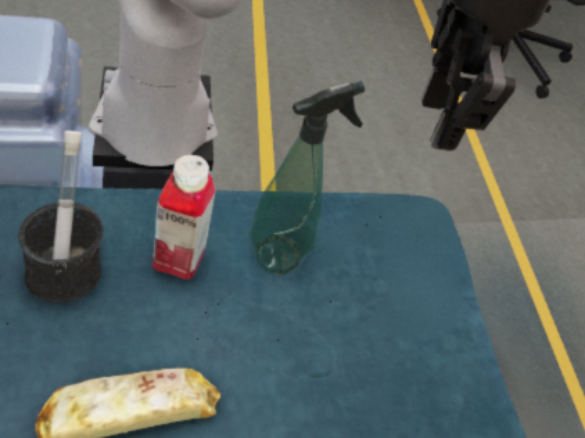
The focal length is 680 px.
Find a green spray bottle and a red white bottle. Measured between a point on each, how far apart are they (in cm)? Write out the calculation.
Green spray bottle: at (290, 216), depth ≈ 85.7 cm
Red white bottle: at (173, 232), depth ≈ 83.3 cm
Offset across the image ≈ 14.0 cm
Depth offset = 85.7 - 83.3 = 2.4 cm
Total distance = √(offset across the image² + depth offset²) = √(14.0² + 2.4²) = 14.2 cm
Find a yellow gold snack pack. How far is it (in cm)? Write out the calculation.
Location: (178, 395)
Edges: (121, 375), (131, 431)
Span in the image = √((131 - 121)² + (431 - 375)²) = 57 px
Physical span ≈ 5.8 cm
Distance = focal length · physical span / span in the image = 680 · 5.8 / 57 = 69.2 cm
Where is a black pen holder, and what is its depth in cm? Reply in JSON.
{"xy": [79, 282], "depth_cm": 81.8}
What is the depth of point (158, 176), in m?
1.021
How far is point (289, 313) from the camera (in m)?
0.904
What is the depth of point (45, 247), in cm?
86.1
